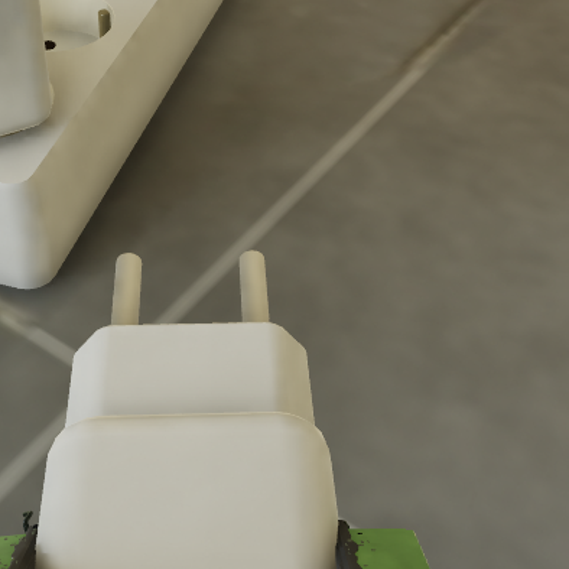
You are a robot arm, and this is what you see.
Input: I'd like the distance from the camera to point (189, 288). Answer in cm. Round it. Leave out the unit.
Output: 24
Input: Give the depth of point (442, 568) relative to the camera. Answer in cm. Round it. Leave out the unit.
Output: 19
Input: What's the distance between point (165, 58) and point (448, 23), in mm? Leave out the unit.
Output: 118
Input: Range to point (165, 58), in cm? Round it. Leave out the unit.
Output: 29
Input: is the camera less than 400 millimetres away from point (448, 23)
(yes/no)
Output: yes
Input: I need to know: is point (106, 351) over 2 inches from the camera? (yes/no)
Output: yes
